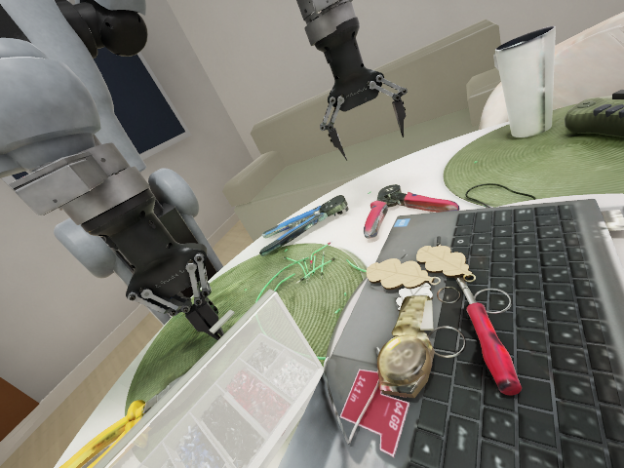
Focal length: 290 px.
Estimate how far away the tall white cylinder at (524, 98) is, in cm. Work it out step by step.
Physical size ≈ 17.7 cm
Edge pixels: (524, 34), (524, 137)
Size in the image = 137 - 34 = 103 px
Distance from the camera = focal length * physical size / size in the image = 290 * 17.7 / 103 = 49.8 cm
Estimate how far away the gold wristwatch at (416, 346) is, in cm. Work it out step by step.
Physical size ≈ 3.4 cm
Edge pixels: (388, 341), (433, 350)
Size in the image = sqrt((433 - 388)^2 + (350 - 341)^2) = 46 px
Distance from the camera = focal length * physical size / size in the image = 290 * 3.4 / 46 = 21.4 cm
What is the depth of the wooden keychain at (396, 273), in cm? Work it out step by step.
Physical size ≈ 6.6 cm
Edge pixels: (366, 273), (428, 273)
Size in the image = 428 - 366 = 62 px
Distance from the camera = focal length * physical size / size in the image = 290 * 6.6 / 62 = 30.9 cm
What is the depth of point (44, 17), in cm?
51.2
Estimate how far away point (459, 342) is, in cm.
23.1
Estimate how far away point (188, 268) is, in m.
0.32
